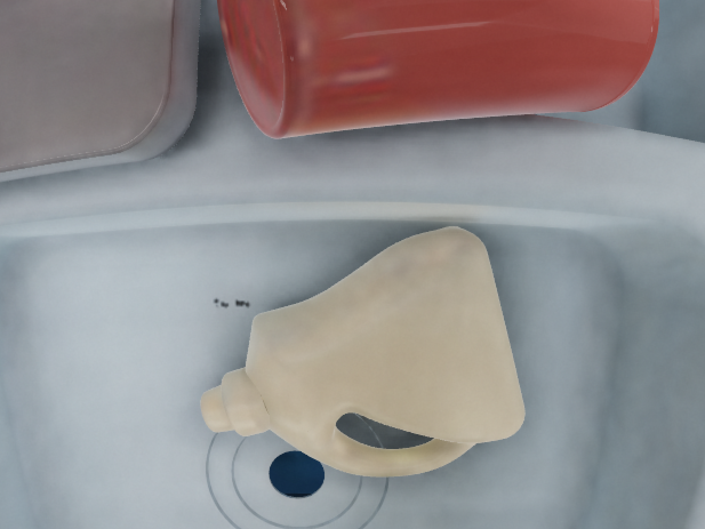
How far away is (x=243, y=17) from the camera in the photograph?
6.5cm

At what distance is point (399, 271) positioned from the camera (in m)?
0.126

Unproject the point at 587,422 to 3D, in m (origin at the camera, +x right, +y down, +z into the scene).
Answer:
(0.076, 0.049, 0.155)

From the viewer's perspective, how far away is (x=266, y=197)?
9.1 cm

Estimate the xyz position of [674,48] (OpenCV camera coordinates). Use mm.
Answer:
(85, -60, 117)

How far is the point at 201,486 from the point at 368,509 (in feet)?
0.184

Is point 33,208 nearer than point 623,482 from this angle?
Yes

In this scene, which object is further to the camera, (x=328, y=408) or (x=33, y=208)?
(x=328, y=408)

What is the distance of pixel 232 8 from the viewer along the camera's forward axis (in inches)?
2.70

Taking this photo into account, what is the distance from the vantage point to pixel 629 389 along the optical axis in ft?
0.453

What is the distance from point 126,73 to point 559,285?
131 millimetres

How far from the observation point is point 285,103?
60mm

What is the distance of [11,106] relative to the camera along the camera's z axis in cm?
6.9

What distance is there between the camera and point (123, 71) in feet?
0.228

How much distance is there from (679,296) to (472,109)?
8.4cm

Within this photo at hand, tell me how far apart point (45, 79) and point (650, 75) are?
146 mm

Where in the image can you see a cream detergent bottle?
(341, 347)

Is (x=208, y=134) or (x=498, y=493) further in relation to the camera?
(x=498, y=493)
